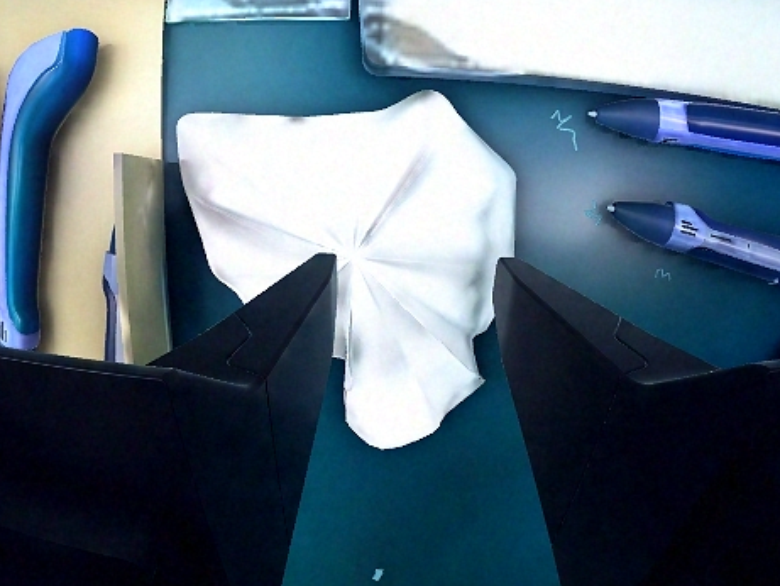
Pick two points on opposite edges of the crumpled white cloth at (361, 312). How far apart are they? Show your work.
Actual size ≈ 14.5 cm
Edges: (341, 113), (375, 446)
Size in pixels = √((375 − 341)² + (446 − 113)²) = 335 px
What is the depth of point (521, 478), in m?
0.249
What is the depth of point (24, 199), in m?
0.218
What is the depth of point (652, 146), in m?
0.238
